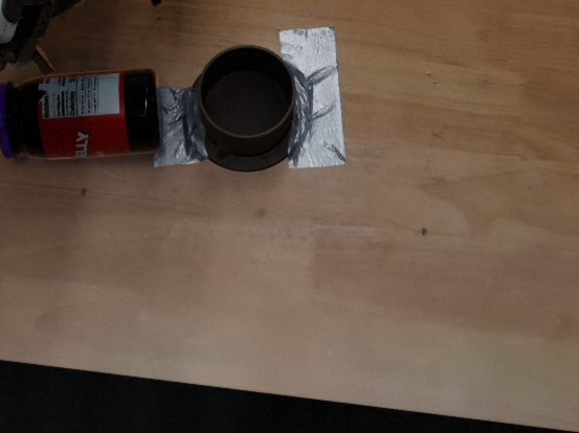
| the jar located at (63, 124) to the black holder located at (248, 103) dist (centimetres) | 16.6 |
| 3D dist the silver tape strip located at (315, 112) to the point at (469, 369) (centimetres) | 25.1 |
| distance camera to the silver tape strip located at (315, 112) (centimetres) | 88.2 |
